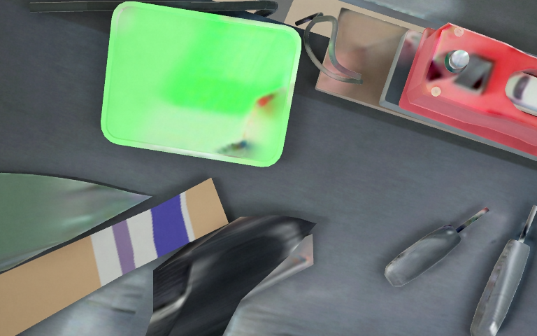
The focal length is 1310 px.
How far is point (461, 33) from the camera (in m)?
0.756
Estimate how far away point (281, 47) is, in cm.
81.7
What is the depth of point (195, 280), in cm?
82.5
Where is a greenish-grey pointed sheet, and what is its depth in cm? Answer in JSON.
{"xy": [45, 215], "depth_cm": 81.8}
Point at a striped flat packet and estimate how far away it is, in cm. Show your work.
Pixel: (120, 246)
Edges: (93, 233), (116, 277)
Apparent size = sqrt((116 - 93)**2 + (277 - 233)**2) = 50 px
Real size ~ 3.1 cm
Depth = focal length * real size / apparent size = 1310 * 3.1 / 50 = 81.2 cm
